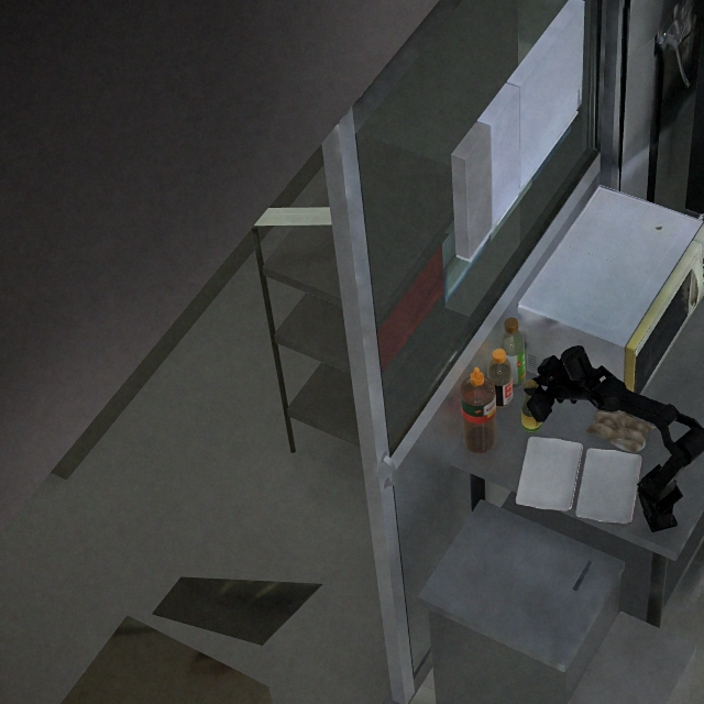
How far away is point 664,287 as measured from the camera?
434.4 centimetres

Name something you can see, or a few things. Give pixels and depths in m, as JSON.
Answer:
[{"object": "large sauce bottle", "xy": [480, 425], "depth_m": 4.301}, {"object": "white plate", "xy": [607, 495], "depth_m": 4.285}]

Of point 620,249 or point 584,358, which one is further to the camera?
point 620,249

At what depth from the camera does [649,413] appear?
3941 mm

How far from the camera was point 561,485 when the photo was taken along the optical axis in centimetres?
431.3

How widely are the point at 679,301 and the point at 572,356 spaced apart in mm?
472

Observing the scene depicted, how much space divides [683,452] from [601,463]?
1.546 ft

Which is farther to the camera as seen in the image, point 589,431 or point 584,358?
point 589,431

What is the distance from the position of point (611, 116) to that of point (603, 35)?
1.014 feet

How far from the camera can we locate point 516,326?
4.350 meters

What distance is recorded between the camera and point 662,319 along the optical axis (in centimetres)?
433.5

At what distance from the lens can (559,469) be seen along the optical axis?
434.4cm

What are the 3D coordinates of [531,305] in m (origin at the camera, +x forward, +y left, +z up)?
(4.344, -0.437, 0.114)

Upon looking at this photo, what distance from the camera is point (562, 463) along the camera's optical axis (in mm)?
4354

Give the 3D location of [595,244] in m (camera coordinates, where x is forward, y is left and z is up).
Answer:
(4.448, -0.607, 0.267)

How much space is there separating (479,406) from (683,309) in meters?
0.628

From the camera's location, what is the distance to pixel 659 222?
4.475 metres
